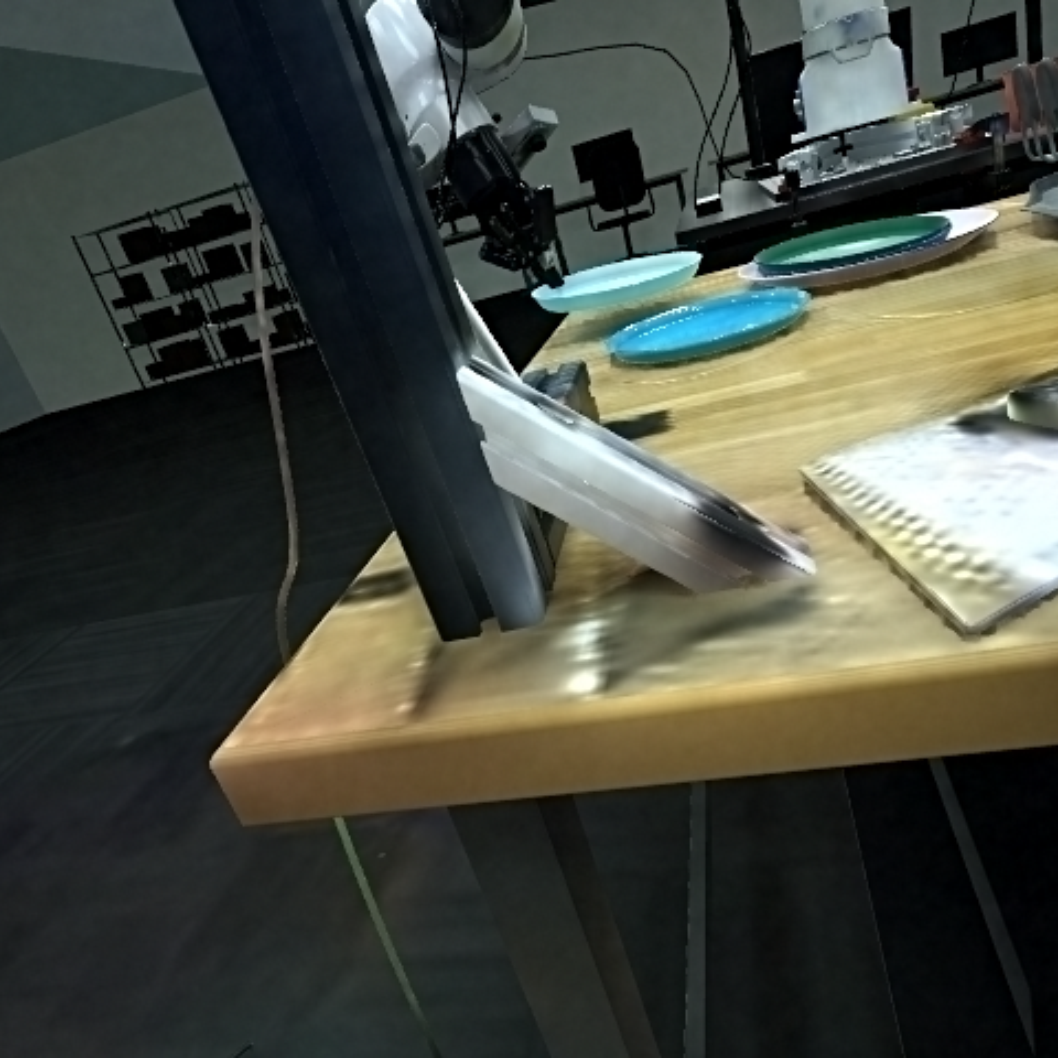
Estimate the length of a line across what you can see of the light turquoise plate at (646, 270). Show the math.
Actual size ≈ 16.9 cm
Edges: (537, 303), (698, 263)
Size in pixels = √((698 − 537)² + (303 − 263)²) = 166 px
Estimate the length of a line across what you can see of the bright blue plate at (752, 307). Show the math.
Actual size ≈ 16.9 cm
Edges: (610, 351), (806, 302)
Size in pixels = √((806 − 610)² + (351 − 302)²) = 202 px
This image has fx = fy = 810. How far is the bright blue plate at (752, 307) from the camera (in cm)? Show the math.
Distance = focal length × actual size ÷ size in pixels = 810 × 16.9 ÷ 202 = 67.8 cm
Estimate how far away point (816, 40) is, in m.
1.145
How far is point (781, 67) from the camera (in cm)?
170.0
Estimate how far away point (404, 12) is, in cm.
87.6
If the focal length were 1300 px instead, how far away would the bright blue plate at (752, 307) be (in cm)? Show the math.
Distance = focal length × actual size ÷ size in pixels = 1300 × 16.9 ÷ 202 = 108.8 cm
